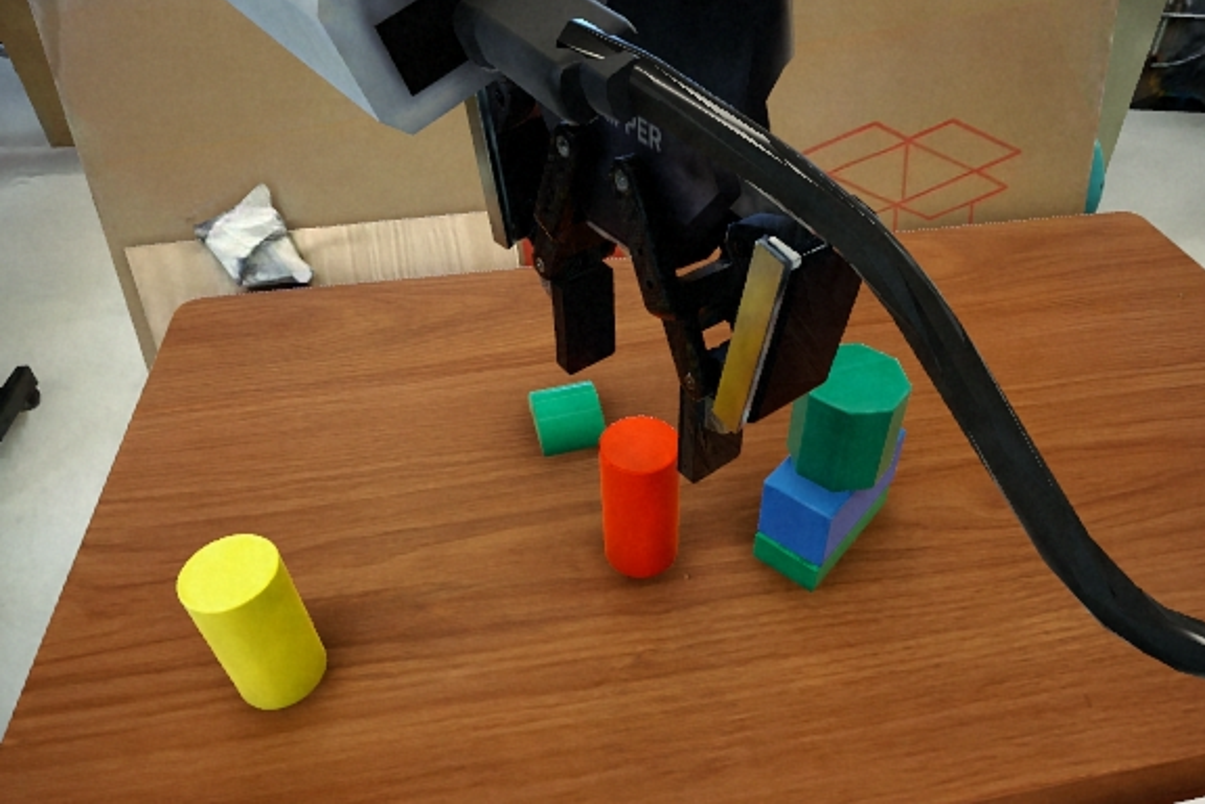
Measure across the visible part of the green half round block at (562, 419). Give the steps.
Real size: about 3.1 cm
Opposite edges: (536, 425), (602, 410)
Apparent size = sqrt((602 - 536)^2 + (425 - 410)^2) = 68 px
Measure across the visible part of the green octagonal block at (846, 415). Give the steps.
Real size: about 5.5 cm
Opposite edges: (826, 489), (866, 345)
Apparent size = sqrt((866 - 826)^2 + (489 - 345)^2) = 149 px
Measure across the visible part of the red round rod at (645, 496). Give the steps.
Real size: about 2.9 cm
Opposite edges: (602, 499), (679, 495)
Apparent size = sqrt((679 - 602)^2 + (499 - 495)^2) = 77 px
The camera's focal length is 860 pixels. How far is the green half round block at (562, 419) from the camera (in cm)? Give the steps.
Depth = focal length * real size / apparent size = 860 * 3.1 / 68 = 39.2 cm
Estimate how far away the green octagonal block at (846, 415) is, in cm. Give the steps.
Depth = focal length * real size / apparent size = 860 * 5.5 / 149 = 31.7 cm
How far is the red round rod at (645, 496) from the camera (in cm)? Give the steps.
Depth = focal length * real size / apparent size = 860 * 2.9 / 77 = 32.4 cm
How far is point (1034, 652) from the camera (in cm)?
31.9
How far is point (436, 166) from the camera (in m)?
0.497
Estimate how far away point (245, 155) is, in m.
0.477
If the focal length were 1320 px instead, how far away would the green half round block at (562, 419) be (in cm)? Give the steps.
Depth = focal length * real size / apparent size = 1320 * 3.1 / 68 = 60.2 cm
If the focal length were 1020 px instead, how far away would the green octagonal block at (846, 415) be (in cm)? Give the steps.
Depth = focal length * real size / apparent size = 1020 * 5.5 / 149 = 37.7 cm
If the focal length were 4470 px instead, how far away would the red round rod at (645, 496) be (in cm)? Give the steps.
Depth = focal length * real size / apparent size = 4470 * 2.9 / 77 = 168.4 cm
